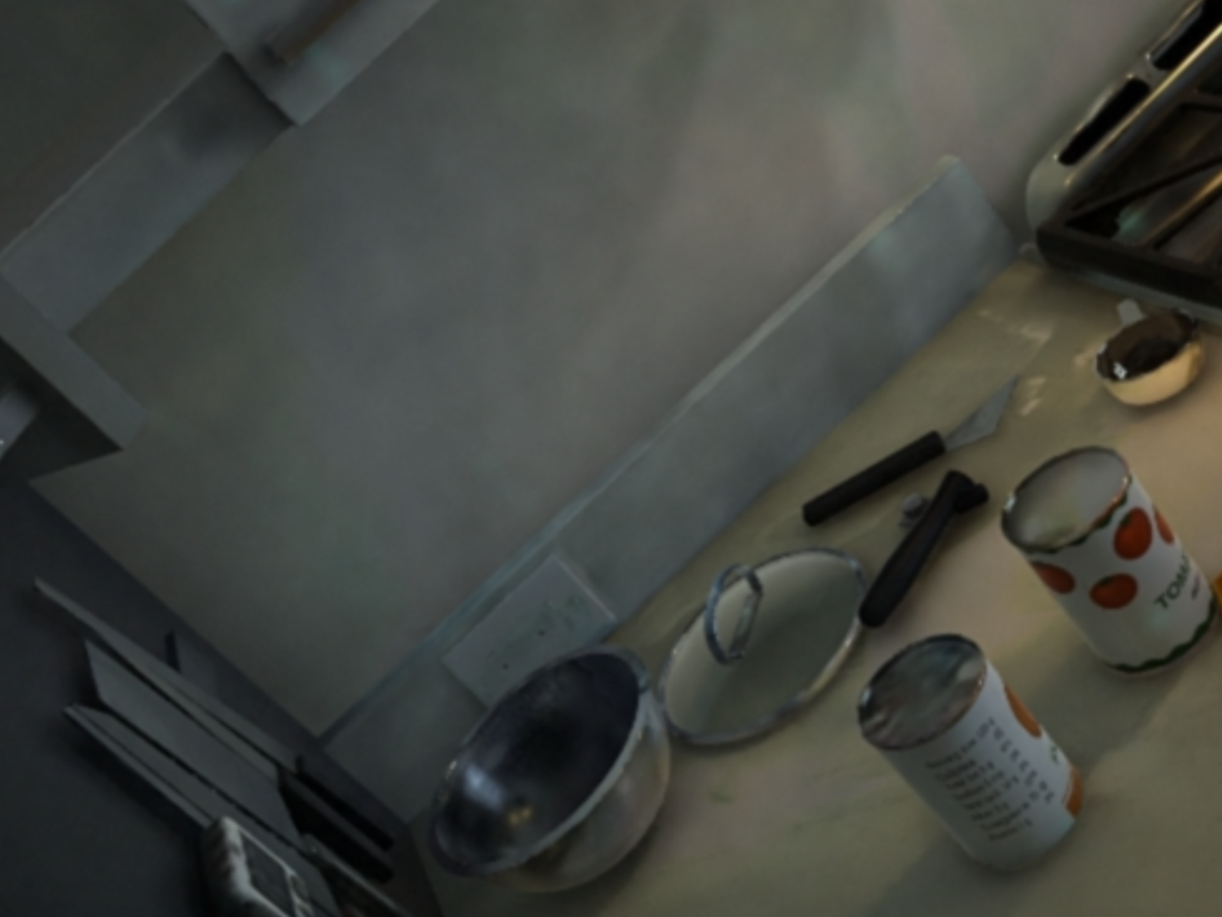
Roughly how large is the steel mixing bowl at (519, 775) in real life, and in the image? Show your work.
True size ≈ 17.4 cm
Opposite edges: (463, 876), (650, 689)
Apparent size = √((650 − 463)² + (876 − 689)²) = 264 px
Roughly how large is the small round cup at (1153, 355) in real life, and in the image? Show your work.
True size ≈ 6.8 cm
Opposite edges: (1104, 344), (1201, 367)
Apparent size = √((1201 − 1104)² + (367 − 344)²) = 100 px
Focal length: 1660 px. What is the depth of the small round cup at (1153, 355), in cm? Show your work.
Distance from the camera = focal length × true size ÷ apparent size = 1660 × 6.8 ÷ 100 = 112.9 cm
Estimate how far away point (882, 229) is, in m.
1.287
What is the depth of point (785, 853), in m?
1.021
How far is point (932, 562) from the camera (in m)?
1.126
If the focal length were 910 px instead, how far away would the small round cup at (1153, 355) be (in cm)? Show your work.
Distance from the camera = focal length × true size ÷ apparent size = 910 × 6.8 ÷ 100 = 61.9 cm
